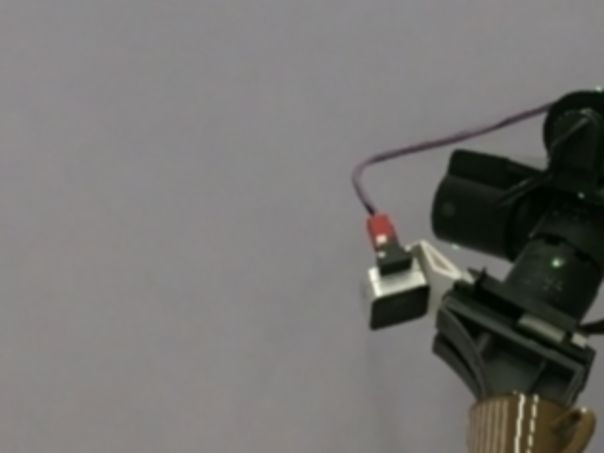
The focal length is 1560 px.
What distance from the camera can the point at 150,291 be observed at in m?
1.217

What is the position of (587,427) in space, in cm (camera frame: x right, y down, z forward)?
(15.8, 11.2, 85.3)

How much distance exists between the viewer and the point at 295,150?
1208 mm

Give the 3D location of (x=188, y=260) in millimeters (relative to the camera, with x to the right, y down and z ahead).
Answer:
(-87, 27, 1215)

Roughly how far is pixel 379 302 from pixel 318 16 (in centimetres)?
29.1

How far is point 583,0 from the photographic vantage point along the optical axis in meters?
1.198

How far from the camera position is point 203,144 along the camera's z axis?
3.962ft

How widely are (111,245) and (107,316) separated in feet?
0.180

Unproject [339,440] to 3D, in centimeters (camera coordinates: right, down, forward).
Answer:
(2.9, 16.9, 122.6)

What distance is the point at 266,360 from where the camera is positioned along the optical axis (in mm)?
1221

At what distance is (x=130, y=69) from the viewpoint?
3.947 ft

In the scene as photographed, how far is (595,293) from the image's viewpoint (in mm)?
995

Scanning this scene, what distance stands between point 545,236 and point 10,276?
0.437m

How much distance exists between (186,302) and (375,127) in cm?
20.0

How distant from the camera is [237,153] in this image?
1208mm

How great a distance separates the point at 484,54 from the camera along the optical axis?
1202 millimetres
